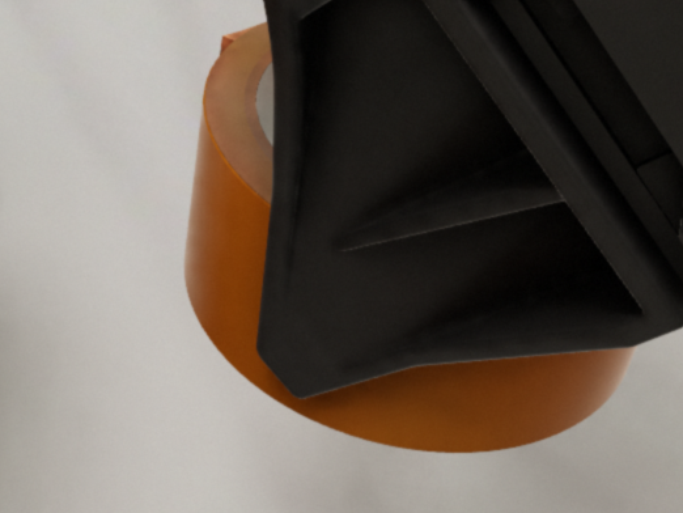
<question>Tell me: point (332,168) or point (363,410), which is nearer the camera?</question>
<answer>point (332,168)</answer>
<question>Tell me the distance from the viewpoint to point (605,367).</question>
<answer>21.7 centimeters</answer>
<question>Which lies at a shorter distance from the camera: point (233,258) or point (363,194)?</question>
<answer>point (363,194)</answer>
<question>Check whether point (242,504) lies at a greater depth than point (442,271).</question>
<answer>yes</answer>
<question>Give an estimate of the distance between point (605,367) and point (363,194).</question>
<answer>6.8 centimeters</answer>
